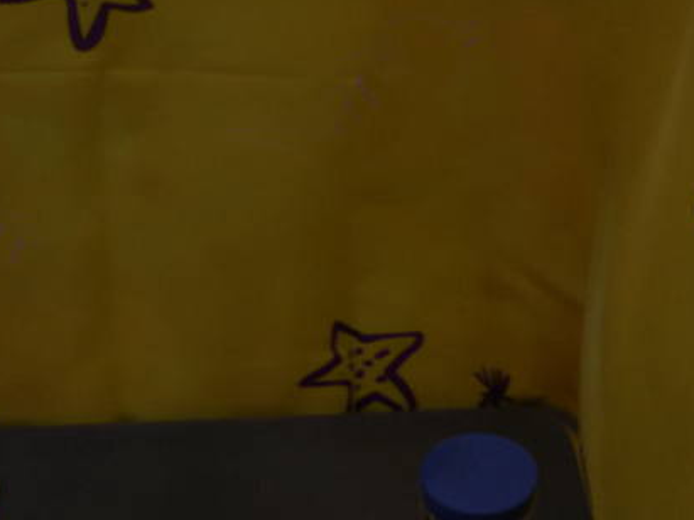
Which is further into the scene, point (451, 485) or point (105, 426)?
Point (105, 426)
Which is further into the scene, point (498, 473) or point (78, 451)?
Point (78, 451)
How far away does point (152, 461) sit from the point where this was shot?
130 cm
